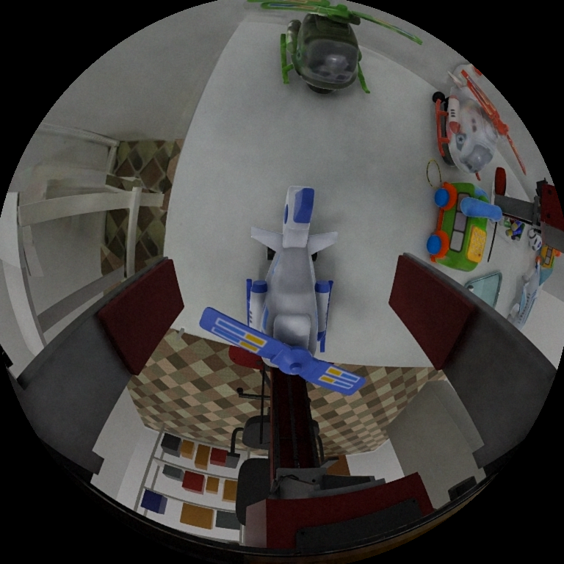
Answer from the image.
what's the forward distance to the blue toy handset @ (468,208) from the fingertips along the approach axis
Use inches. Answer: 3.7 inches
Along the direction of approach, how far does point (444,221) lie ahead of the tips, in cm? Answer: 14.2 centimeters
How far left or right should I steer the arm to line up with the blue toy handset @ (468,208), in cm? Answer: 20.2 centimeters right
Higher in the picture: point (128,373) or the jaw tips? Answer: the jaw tips
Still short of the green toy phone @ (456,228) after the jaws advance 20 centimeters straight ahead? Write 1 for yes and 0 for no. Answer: 0
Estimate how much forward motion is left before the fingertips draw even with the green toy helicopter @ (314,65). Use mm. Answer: 106 millimeters
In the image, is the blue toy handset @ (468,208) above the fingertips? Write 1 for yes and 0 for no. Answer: 1
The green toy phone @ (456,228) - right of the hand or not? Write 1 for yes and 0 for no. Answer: 1
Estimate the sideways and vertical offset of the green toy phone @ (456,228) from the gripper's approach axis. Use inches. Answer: 8.4 inches right, 0.7 inches up
